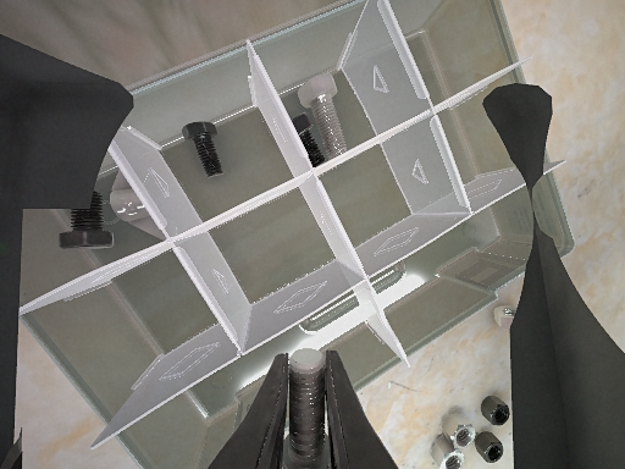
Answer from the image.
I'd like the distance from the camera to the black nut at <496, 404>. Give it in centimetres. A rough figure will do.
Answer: 20 cm
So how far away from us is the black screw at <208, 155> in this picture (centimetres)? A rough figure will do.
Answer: 13 cm
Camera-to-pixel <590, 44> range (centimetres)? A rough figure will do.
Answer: 20 cm
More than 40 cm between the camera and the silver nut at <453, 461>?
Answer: No
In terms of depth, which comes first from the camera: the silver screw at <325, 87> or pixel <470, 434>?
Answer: The silver screw at <325, 87>
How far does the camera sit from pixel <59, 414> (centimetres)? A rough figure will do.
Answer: 15 cm
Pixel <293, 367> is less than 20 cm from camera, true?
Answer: Yes
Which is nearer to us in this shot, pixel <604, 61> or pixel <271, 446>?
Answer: Pixel <271, 446>
